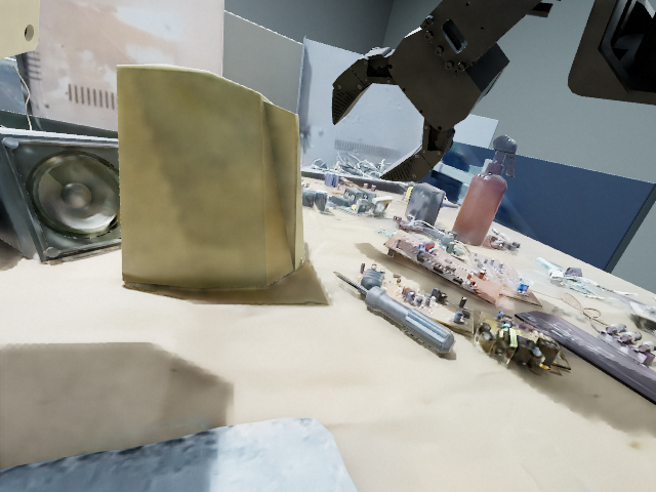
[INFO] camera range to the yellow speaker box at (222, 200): 0.238 metres
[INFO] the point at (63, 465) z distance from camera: 0.124 metres
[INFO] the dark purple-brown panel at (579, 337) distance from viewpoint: 0.328 metres
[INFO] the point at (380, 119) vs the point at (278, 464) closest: the point at (278, 464)
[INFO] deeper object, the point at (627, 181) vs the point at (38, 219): the point at (627, 181)
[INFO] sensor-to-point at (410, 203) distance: 0.662 metres
